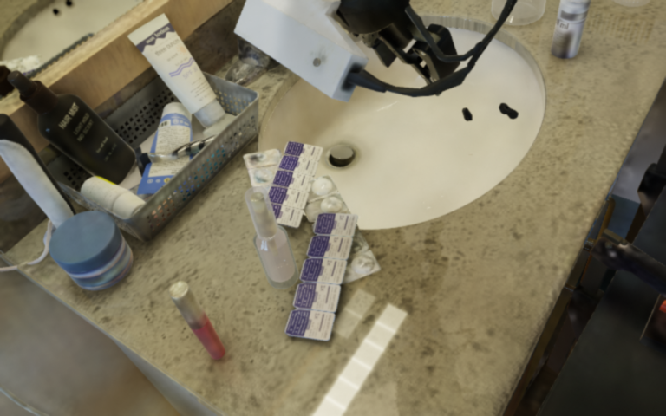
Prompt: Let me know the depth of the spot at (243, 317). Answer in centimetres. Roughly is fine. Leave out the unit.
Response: 57

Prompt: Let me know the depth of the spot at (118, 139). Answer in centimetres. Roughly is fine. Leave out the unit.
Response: 69

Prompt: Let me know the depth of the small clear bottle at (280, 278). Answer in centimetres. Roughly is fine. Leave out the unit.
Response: 56

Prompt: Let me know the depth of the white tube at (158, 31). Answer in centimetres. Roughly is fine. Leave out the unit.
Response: 71

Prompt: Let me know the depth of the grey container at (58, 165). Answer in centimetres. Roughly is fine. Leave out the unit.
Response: 67

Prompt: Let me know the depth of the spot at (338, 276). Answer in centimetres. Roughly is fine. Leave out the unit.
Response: 57

